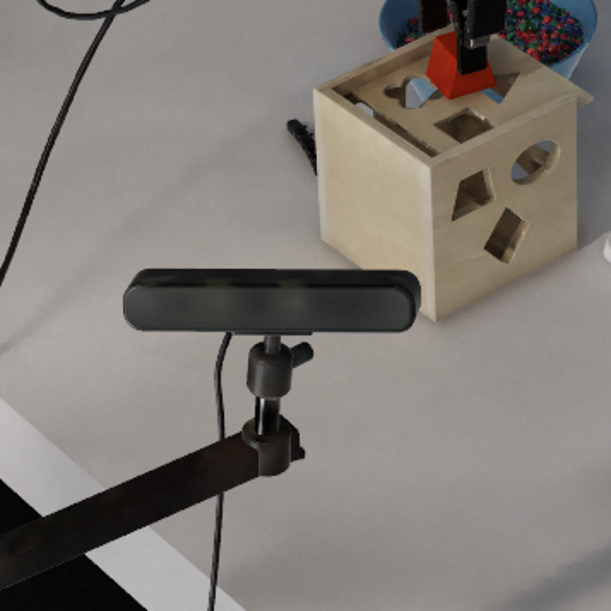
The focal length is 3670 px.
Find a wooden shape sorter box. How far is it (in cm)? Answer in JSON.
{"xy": [384, 178], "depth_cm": 271.2}
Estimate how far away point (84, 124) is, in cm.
297.9
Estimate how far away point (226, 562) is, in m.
2.524
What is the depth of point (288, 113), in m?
2.973
